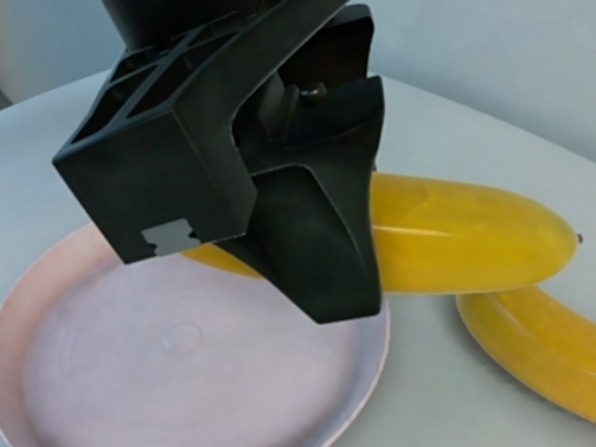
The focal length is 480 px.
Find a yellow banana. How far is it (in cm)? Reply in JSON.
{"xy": [481, 255], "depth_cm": 13.4}
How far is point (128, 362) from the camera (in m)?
0.203
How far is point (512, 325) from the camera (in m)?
0.183
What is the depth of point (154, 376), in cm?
19.8
